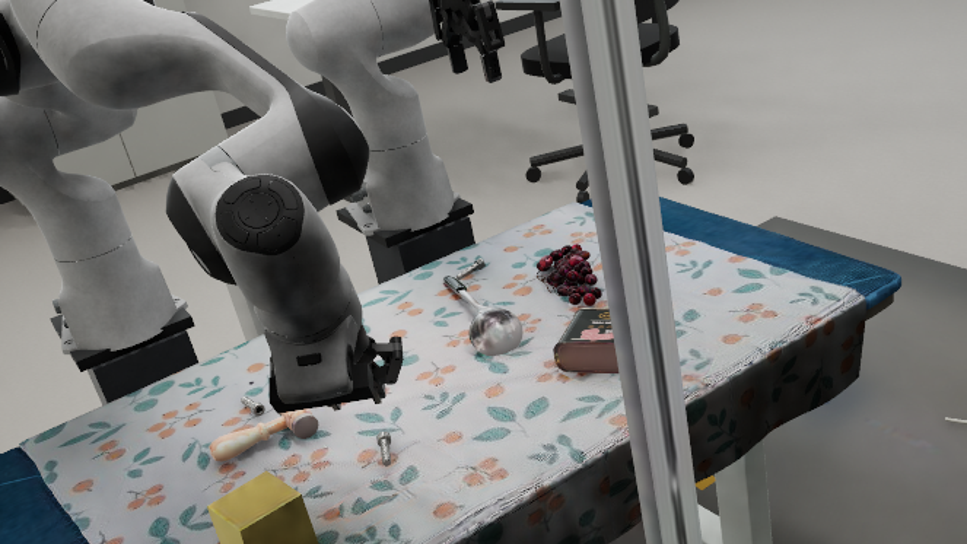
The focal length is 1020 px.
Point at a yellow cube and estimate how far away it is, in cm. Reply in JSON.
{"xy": [254, 522], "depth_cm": 96.8}
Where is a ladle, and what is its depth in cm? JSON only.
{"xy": [502, 334], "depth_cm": 130.7}
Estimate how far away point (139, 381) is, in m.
1.51
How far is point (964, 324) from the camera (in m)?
2.45
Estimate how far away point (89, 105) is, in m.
1.35
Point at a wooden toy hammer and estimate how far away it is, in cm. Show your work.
Position in the image: (232, 442)
Edge pixels: (210, 448), (316, 419)
Apparent size = √((316 - 210)² + (448 - 419)²) = 110 px
True size ≈ 12.3 cm
Distance from the camera = focal length × true size / apparent size = 1020 × 12.3 / 110 = 114.1 cm
